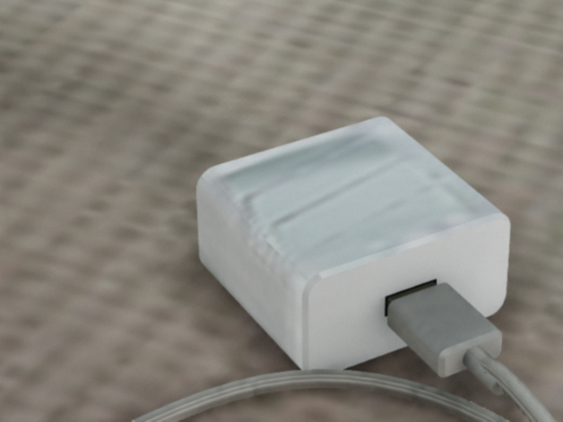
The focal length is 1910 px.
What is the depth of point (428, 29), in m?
0.538
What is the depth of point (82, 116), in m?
0.496
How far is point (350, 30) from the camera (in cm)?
53.6
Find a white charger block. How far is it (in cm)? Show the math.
Pixel: (348, 186)
Edge pixels: (222, 284), (491, 203)
Apparent size = sqrt((491 - 222)**2 + (284 - 203)**2) = 281 px
Real size ~ 6.2 cm
Depth = focal length * real size / apparent size = 1910 * 6.2 / 281 = 42.1 cm
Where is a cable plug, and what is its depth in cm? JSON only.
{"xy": [432, 322], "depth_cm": 39.3}
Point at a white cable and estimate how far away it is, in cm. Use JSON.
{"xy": [236, 393], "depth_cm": 39.7}
